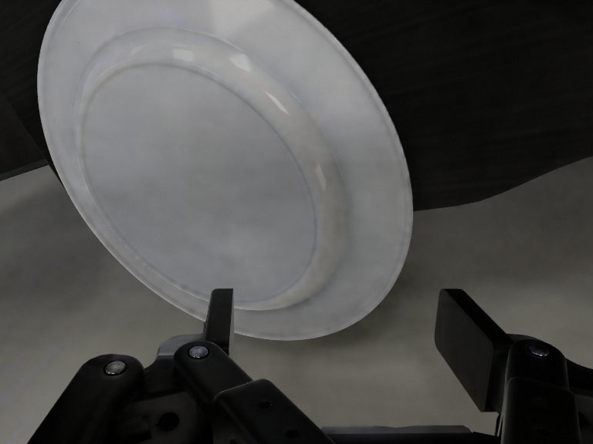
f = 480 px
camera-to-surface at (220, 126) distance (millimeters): 180
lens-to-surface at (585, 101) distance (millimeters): 140
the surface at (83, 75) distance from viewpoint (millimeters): 198
